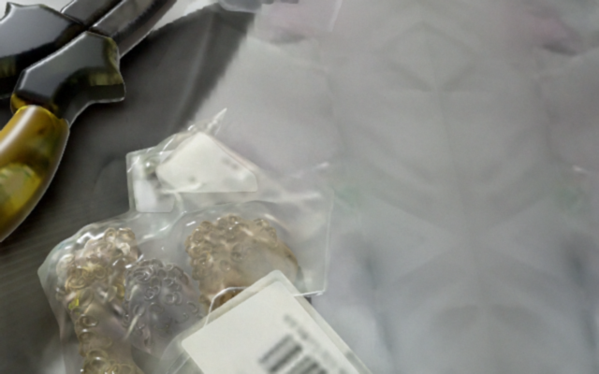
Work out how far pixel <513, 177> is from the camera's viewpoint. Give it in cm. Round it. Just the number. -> 21
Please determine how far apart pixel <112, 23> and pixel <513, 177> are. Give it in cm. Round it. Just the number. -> 13
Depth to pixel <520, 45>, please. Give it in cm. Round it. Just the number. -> 24
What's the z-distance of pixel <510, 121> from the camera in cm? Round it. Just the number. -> 22
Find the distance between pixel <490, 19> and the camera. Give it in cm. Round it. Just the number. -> 24
